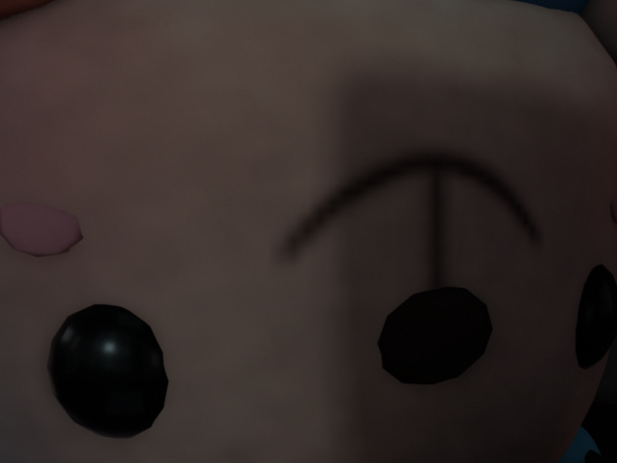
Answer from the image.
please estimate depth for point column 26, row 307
7.1 cm
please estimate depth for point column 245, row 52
6.7 cm
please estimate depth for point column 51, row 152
6.8 cm
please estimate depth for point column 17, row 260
7.0 cm
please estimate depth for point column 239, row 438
7.0 cm
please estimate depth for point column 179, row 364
6.8 cm
